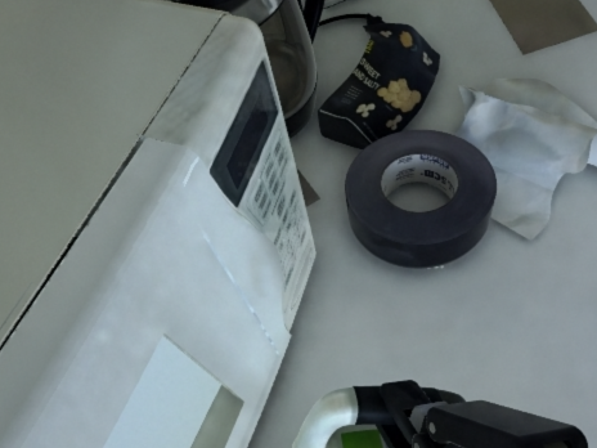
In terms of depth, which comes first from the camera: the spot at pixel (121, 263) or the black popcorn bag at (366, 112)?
The nearer to the camera, of the spot at pixel (121, 263) and the black popcorn bag at (366, 112), is the spot at pixel (121, 263).
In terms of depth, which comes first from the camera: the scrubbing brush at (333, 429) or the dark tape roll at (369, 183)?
The nearer to the camera, of the scrubbing brush at (333, 429) and the dark tape roll at (369, 183), is the scrubbing brush.
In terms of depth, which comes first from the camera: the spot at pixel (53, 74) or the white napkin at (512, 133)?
The nearer to the camera, of the spot at pixel (53, 74) and the white napkin at (512, 133), is the spot at pixel (53, 74).
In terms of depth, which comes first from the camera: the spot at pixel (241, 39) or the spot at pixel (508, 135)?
The nearer to the camera, of the spot at pixel (241, 39) and the spot at pixel (508, 135), is the spot at pixel (241, 39).
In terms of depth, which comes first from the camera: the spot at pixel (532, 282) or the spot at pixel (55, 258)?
The nearer to the camera, of the spot at pixel (532, 282) and the spot at pixel (55, 258), is the spot at pixel (55, 258).
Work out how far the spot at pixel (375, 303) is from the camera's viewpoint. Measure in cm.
Along the camera's viewing axis, the spot at pixel (375, 303) is 51.7cm out.
